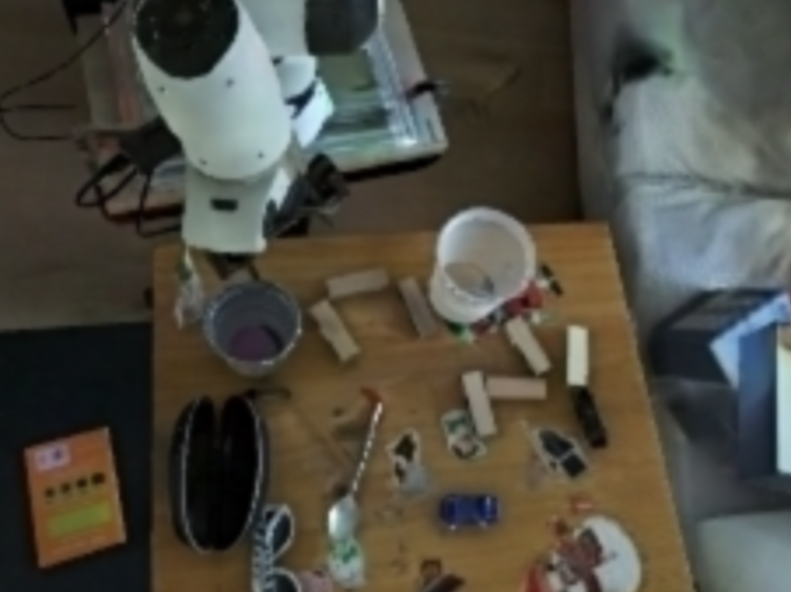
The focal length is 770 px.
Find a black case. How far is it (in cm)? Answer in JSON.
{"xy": [225, 509], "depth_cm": 84.7}
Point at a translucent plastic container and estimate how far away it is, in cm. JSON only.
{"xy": [463, 253], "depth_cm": 100.3}
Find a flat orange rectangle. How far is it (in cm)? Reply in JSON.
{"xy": [71, 530], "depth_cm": 127.5}
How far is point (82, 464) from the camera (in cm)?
131.7
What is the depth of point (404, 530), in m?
0.878
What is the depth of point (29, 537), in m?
1.268
